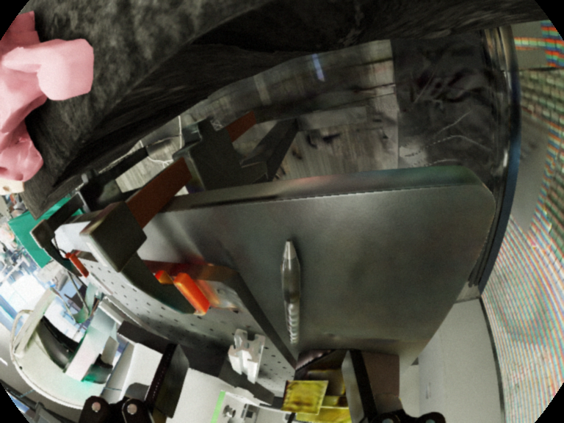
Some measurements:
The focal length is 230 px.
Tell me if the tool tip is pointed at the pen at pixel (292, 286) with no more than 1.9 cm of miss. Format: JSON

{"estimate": false}

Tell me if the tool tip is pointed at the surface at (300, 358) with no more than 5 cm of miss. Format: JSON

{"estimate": false}

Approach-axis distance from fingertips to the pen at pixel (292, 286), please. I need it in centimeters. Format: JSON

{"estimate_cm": 2.1}

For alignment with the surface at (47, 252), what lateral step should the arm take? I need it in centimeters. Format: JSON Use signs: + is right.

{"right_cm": -27.8}

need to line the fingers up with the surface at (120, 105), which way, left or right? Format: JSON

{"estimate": "left"}

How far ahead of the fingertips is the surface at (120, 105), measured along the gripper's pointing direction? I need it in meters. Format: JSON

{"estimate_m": 0.060}

